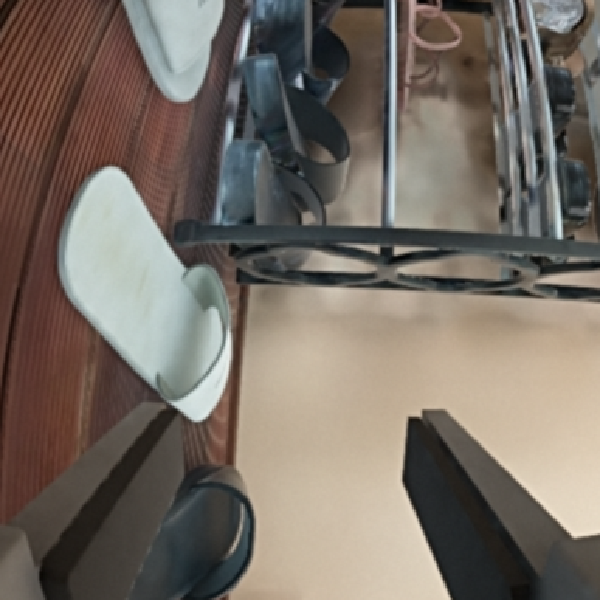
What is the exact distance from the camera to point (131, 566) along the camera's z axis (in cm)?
4.8

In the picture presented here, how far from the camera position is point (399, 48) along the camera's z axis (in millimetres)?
484

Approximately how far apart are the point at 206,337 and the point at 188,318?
0.050 metres

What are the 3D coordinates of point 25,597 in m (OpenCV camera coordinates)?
(-0.023, 0.024, 0.030)

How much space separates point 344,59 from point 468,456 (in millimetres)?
584

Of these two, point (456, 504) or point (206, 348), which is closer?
point (456, 504)

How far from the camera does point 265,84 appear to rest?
1.296 ft

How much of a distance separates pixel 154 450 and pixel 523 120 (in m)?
0.493

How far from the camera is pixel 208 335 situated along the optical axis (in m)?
0.479

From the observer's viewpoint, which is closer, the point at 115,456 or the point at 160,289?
the point at 115,456

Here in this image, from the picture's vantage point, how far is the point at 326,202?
63.1 cm

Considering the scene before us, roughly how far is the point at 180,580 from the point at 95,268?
0.257m

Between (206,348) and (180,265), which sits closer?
(180,265)

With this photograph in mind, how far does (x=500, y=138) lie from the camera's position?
557 mm

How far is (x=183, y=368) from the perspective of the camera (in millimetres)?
419

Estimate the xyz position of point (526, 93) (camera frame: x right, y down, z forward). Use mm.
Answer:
(231, -219, 439)

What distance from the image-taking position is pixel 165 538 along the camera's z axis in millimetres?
327
